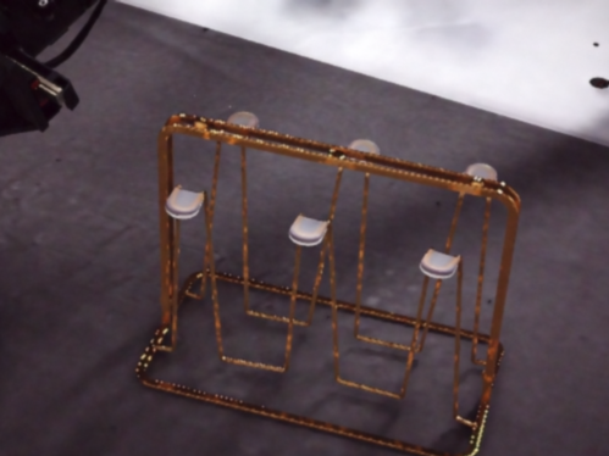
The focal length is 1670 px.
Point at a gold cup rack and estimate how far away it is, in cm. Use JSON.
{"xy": [447, 263], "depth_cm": 100.4}
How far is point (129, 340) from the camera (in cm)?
115.2
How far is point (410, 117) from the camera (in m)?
1.404
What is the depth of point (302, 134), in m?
1.373
